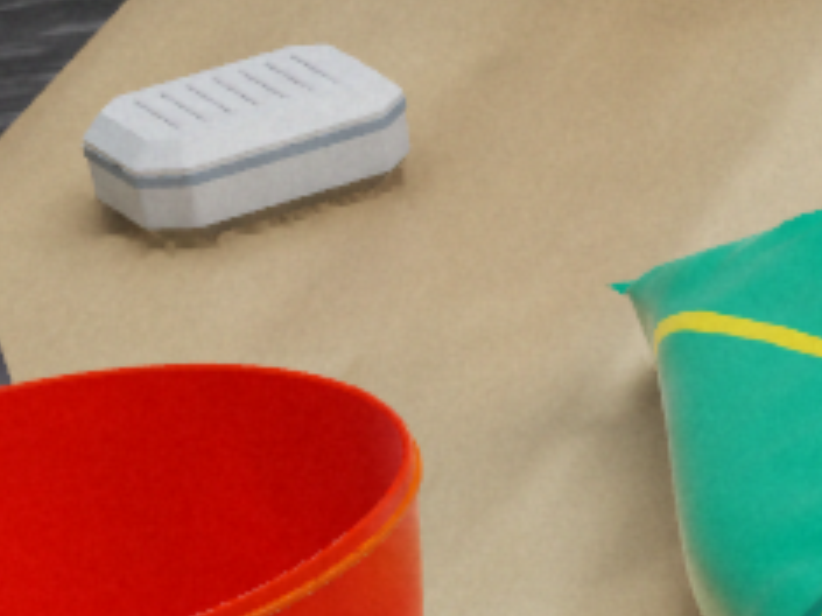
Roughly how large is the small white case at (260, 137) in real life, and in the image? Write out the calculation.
Real size ≈ 6.8 cm
Endpoints: (94, 186), (405, 96)
Apparent size = √((405 - 94)² + (186 - 96)²) = 324 px
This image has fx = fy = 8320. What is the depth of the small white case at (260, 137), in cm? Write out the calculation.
Distance = focal length × real size / apparent size = 8320 × 6.8 / 324 = 174.6 cm
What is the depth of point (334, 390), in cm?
138.5
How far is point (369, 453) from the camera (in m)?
1.379
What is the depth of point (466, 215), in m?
1.713
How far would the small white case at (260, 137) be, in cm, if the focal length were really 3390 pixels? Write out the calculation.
Distance = focal length × real size / apparent size = 3390 × 6.8 / 324 = 71.1 cm
